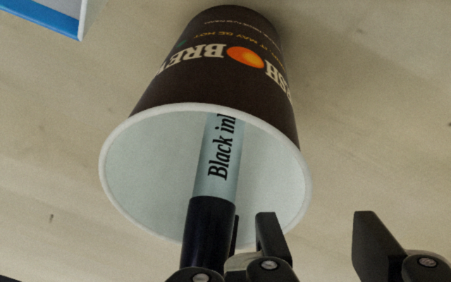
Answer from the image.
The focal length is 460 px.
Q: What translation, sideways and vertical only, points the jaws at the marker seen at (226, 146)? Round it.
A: left by 0.03 m, then up by 0.02 m
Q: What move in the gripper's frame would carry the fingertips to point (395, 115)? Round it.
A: right by 0.08 m, then up by 0.02 m, then forward by 0.13 m
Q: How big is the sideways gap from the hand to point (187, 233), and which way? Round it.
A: left by 0.05 m
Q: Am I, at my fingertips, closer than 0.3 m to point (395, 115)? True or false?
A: true
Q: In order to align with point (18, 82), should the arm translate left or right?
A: left
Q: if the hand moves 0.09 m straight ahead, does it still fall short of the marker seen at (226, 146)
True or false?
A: false
